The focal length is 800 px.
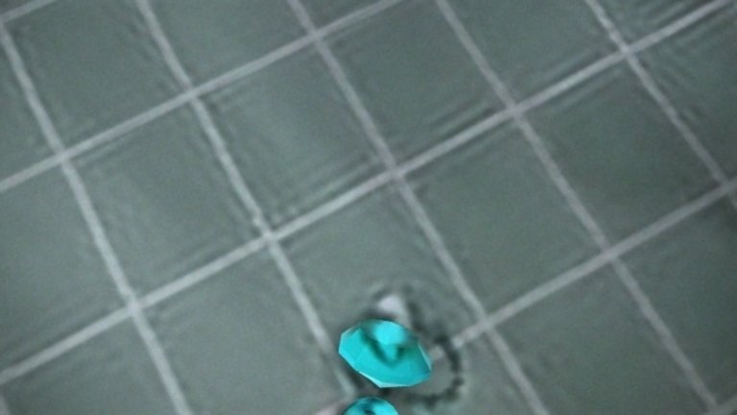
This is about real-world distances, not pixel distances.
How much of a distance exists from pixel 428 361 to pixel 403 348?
0.033ft

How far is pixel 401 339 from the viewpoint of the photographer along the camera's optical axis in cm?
19.0

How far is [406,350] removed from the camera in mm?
185

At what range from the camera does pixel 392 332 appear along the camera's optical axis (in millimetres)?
192

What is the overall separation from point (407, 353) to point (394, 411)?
0.049 ft

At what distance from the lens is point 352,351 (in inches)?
7.35

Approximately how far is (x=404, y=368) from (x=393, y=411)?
0.012m

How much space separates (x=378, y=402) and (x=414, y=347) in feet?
0.053

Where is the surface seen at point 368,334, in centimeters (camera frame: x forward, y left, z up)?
(18.7, 0.0, -3.0)

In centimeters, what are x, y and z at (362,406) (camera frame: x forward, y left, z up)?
(19.2, 0.2, -4.8)

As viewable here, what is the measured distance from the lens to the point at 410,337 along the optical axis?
0.192 metres

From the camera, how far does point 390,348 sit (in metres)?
0.184

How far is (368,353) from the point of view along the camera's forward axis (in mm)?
184

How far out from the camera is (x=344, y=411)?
19.5cm
